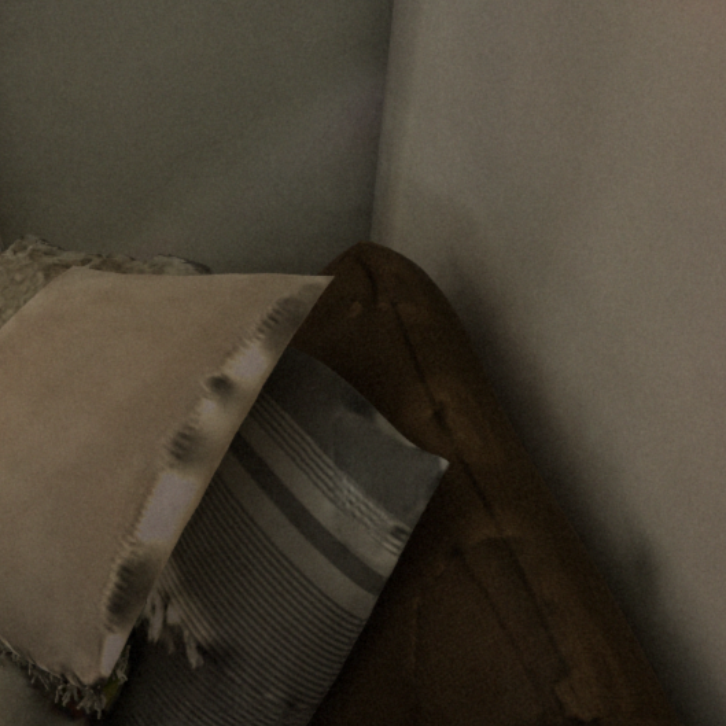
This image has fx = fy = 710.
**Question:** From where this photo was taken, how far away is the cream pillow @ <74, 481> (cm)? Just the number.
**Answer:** 61.0

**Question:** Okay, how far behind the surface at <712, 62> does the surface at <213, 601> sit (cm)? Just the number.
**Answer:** 15.9

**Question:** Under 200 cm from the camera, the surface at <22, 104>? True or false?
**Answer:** true

